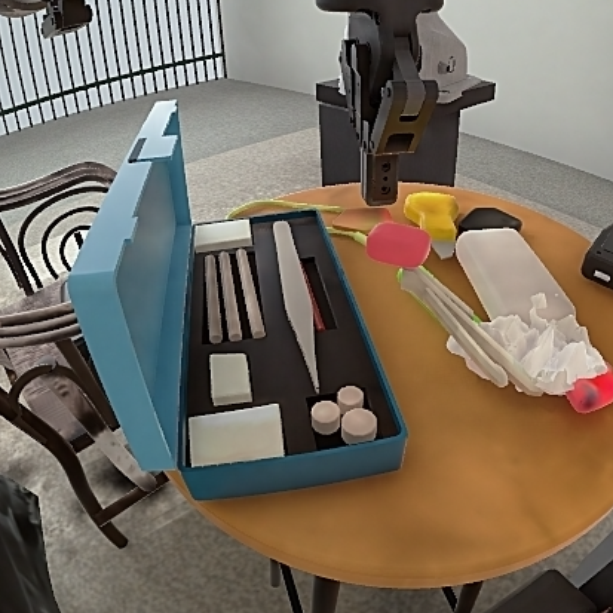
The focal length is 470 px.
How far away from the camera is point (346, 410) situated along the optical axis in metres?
0.18

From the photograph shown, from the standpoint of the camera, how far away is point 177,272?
0.24 meters

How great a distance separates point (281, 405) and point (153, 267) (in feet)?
0.27

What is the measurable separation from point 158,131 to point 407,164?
0.42 meters

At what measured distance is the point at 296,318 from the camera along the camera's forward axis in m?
0.22

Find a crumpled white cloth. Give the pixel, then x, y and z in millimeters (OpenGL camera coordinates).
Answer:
(526,330), at (101, -13, -201)

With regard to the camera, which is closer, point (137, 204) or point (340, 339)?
point (137, 204)

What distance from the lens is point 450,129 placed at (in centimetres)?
58.6

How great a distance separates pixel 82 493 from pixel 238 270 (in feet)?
2.23

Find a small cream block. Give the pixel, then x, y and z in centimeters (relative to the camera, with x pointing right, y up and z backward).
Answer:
(233,391), at (-2.8, -3.4, -18.2)

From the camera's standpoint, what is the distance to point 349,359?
0.20 metres

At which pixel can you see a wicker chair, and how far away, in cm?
(55, 400), 74.9 cm

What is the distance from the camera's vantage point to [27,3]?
27.4 centimetres

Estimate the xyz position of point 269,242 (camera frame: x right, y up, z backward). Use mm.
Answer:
(-22, 38, -277)

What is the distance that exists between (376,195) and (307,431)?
0.564 feet

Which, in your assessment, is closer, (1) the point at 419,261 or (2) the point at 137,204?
(2) the point at 137,204

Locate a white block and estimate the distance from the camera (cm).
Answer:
(210, 235), 27.8 cm

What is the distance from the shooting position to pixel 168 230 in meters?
0.25

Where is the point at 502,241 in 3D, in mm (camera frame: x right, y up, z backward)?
(113, 36, -254)

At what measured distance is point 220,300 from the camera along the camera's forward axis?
23.9cm

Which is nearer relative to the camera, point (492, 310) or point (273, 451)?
point (273, 451)
